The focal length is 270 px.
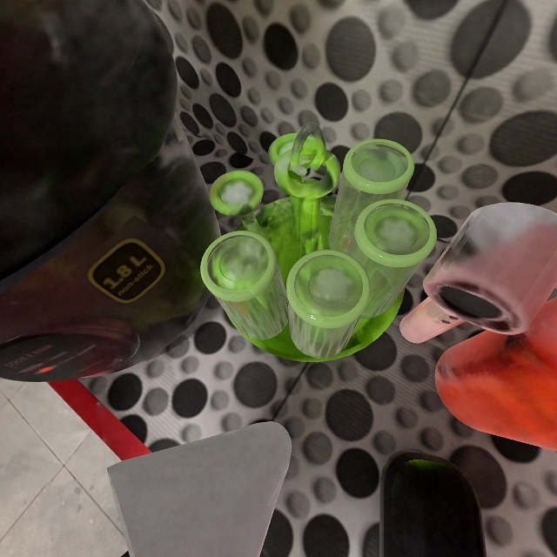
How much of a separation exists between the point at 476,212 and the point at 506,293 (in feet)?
0.180

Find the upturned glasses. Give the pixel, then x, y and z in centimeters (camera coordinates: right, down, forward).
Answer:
[327, 327], at (2.9, 2.9, 16.0)

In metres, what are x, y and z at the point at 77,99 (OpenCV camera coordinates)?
(-0.088, -0.078, 0.117)

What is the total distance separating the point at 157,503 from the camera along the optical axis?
0.104 metres

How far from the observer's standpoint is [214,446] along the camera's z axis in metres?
0.149

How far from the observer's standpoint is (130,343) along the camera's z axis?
0.661ft

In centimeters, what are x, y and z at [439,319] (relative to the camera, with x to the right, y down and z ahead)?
(12.3, 3.2, 20.4)

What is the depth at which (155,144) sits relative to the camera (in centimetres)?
15.2

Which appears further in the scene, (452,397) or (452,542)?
(452,397)

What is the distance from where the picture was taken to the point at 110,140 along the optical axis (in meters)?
0.127

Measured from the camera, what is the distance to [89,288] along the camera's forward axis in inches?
5.92

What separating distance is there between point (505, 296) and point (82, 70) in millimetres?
220

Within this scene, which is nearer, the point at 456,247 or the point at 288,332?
the point at 456,247

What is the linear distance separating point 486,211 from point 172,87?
7.87 inches

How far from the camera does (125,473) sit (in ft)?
0.336

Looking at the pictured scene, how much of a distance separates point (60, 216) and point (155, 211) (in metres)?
0.052

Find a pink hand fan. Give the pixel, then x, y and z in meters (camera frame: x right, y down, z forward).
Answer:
(471, 271), at (0.098, -0.003, 0.137)

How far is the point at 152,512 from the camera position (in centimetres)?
10.1

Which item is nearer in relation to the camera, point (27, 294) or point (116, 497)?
point (116, 497)

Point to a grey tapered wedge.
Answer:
(174, 516)
